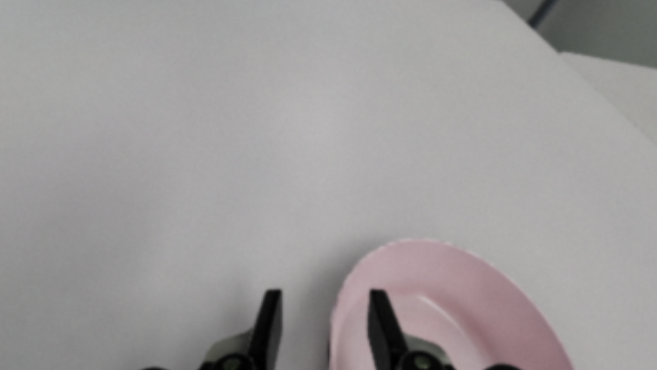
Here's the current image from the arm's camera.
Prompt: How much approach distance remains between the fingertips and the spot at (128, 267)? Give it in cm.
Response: ~5 centimetres

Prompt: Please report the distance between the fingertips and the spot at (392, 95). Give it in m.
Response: ~0.27 metres

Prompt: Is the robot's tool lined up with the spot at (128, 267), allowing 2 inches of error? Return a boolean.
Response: False

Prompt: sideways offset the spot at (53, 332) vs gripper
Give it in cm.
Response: 13 centimetres left

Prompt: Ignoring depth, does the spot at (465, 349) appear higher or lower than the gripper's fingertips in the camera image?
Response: Lower

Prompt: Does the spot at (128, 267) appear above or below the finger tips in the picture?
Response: Above

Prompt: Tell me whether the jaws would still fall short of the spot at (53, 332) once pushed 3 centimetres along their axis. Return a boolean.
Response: False

